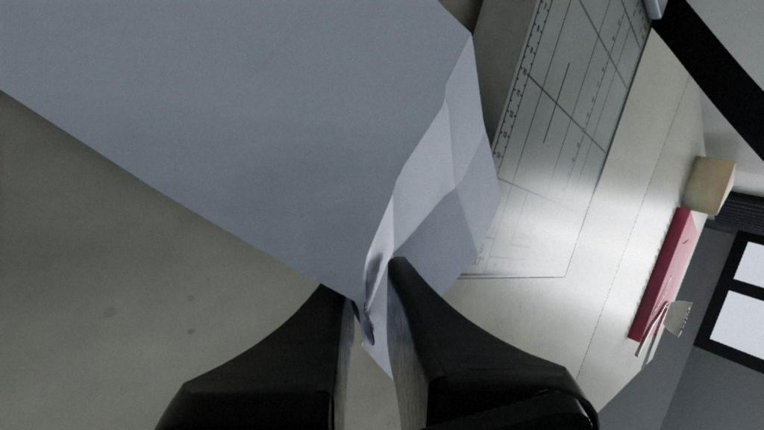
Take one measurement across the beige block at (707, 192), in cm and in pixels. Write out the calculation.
Physical size ~ 13.0 cm
Edge pixels: (701, 212), (717, 159)
Size in pixels = sqrt((717 - 701)**2 + (212 - 159)**2) = 55 px
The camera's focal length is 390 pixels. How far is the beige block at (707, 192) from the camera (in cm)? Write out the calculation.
Distance from the camera = focal length * physical size / size in pixels = 390 * 13.0 / 55 = 92.2 cm
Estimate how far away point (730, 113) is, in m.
0.266
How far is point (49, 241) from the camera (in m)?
0.103
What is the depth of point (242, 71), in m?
0.087
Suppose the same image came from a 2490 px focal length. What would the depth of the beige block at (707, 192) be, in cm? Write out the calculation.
Distance from the camera = focal length * physical size / size in pixels = 2490 * 13.0 / 55 = 588.5 cm
